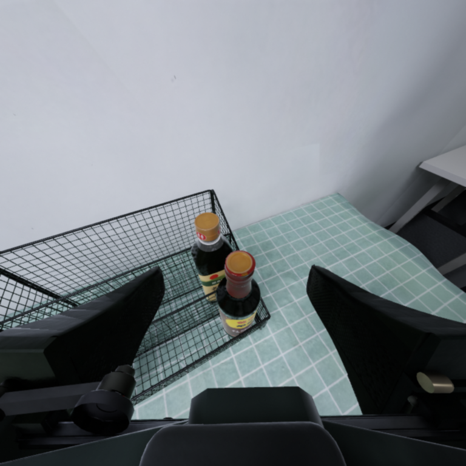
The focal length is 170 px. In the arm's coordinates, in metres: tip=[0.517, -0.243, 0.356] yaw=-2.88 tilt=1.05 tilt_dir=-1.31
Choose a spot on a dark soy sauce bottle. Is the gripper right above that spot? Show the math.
Dark soy sauce bottle: pixel (235, 287)
Spot straight below the gripper: (234, 346)
Offset right in the picture ≈ 0.001 m
Offset up in the picture ≈ 0.024 m
Picture right, in the arm's axes = (cos(yaw), sin(yaw)) = (cos(-2.88), sin(-2.88)) = (-0.966, -0.259)
Picture up, in the arm's axes = (-sin(yaw), cos(yaw)) = (0.259, -0.966)
Move = offset right · picture right + offset up · picture up = 0.001 · (-0.966, -0.259) + 0.024 · (0.259, -0.966) = (0.005, -0.023) m
Target = tip + move = (0.517, -0.243) + (0.005, -0.023) = (0.522, -0.266) m
Length of the move = √(0.005² + (-0.023)²) = 0.024 m
Lined up (within 0.02 m)? 0.024 ≥ 0.02, so no
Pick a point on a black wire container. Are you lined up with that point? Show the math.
Black wire container: pixel (3, 272)
Spot straight below the gripper: (234, 346)
Offset right in the picture ≈ -0.350 m
Offset up in the picture ≈ 0.075 m
Picture right, in the arm's axes = (cos(yaw), sin(yaw)) = (cos(-2.88), sin(-2.88)) = (-0.966, -0.259)
Picture up, in the arm's axes = (-sin(yaw), cos(yaw)) = (0.259, -0.966)
Move = offset right · picture right + offset up · picture up = -0.350 · (-0.966, -0.259) + 0.075 · (0.259, -0.966) = (0.358, 0.018) m
Target = tip + move = (0.517, -0.243) + (0.358, 0.018) = (0.875, -0.225) m
Length of the move = √(0.358² + 0.018²) = 0.358 m
Lined up (within 0.02 m)? 0.358 ≥ 0.02, so no
